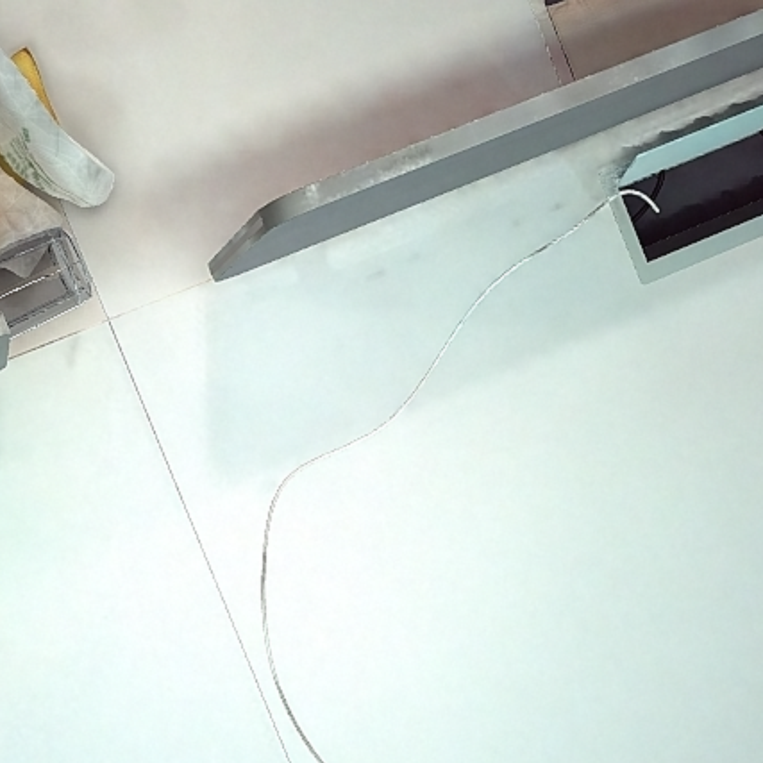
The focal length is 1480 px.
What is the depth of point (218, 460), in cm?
138.1
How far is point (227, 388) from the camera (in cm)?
138.5
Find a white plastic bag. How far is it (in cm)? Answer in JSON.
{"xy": [0, 81], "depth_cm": 125.3}
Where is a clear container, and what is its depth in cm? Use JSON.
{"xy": [50, 274], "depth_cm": 128.8}
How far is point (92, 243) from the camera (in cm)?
136.7
